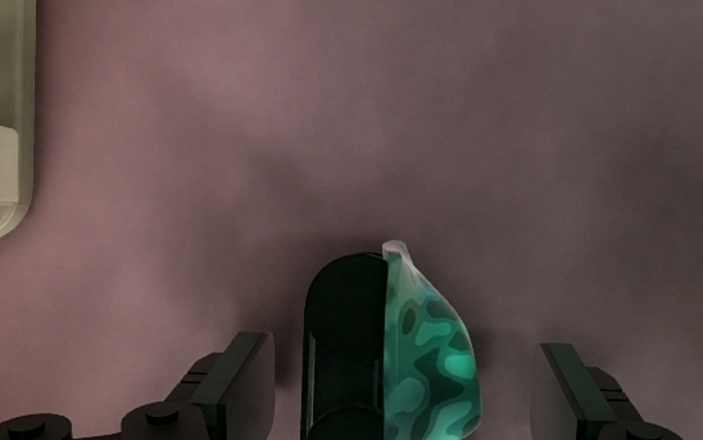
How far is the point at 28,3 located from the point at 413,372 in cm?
12.1

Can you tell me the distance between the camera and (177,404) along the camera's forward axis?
0.370 feet

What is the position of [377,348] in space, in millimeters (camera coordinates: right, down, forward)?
(5, 24, 128)

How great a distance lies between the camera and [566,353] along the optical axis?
13.7cm

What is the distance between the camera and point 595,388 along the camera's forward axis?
12.2 centimetres

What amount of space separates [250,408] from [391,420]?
0.03 m

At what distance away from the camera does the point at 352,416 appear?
12.8 centimetres

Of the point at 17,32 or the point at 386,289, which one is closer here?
the point at 386,289

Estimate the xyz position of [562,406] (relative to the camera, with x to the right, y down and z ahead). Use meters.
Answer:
(0.037, 0.032, 0.120)

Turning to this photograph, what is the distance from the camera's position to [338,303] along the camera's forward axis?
0.13 m

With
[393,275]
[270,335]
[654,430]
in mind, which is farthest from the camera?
[270,335]

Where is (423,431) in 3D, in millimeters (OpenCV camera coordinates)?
(14, 39, 130)

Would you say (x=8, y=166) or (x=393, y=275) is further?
(x=8, y=166)

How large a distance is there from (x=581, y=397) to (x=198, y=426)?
0.208 feet

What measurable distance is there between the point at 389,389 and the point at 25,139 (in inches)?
4.04

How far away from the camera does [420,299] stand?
13.1 cm

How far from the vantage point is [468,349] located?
5.35 inches

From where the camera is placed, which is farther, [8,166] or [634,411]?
[8,166]

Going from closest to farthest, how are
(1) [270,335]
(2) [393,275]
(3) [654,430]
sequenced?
(3) [654,430] < (2) [393,275] < (1) [270,335]

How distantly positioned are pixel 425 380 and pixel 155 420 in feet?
0.16

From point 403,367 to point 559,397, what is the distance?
0.092 feet

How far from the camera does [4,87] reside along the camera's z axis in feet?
0.53

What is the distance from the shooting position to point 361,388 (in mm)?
133
